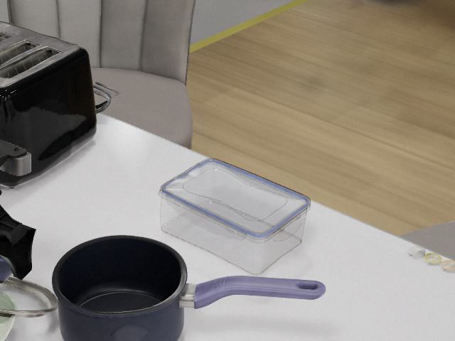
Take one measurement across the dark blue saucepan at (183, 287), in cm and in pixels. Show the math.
True span ≈ 33.8 cm
Edge pixels: (52, 287), (325, 287)
Span in pixels = 325 − 52 = 273 px
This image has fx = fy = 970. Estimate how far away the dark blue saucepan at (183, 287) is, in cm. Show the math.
Distance from the camera = focal length × true span / span in pixels = 970 × 33.8 / 273 = 120.1 cm
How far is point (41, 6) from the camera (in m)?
2.458
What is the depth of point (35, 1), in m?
2.442
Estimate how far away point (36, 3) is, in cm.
244.6
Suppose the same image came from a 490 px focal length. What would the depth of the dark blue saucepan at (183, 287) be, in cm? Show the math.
Distance from the camera = focal length × true span / span in pixels = 490 × 33.8 / 273 = 60.7 cm
